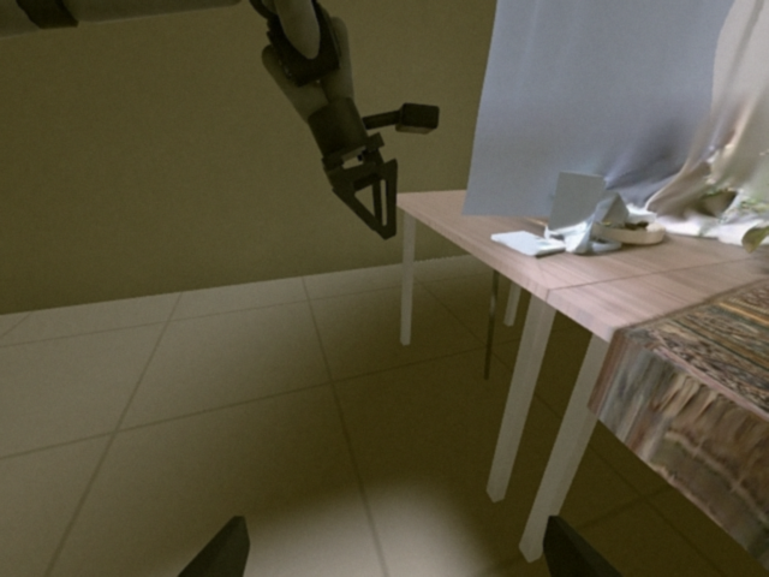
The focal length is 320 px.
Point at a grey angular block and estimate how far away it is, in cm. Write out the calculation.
Pixel: (586, 200)
Endpoints: (581, 252), (597, 175)
Apparent size = √((597 − 581)² + (252 − 175)²) = 79 px
Physical size ≈ 16.4 cm
Depth = focal length × physical size / apparent size = 320 × 16.4 / 79 = 66.4 cm
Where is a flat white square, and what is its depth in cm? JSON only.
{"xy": [561, 241], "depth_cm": 73.8}
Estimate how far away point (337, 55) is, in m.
0.30
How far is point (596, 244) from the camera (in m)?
0.72
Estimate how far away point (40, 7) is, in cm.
20.6
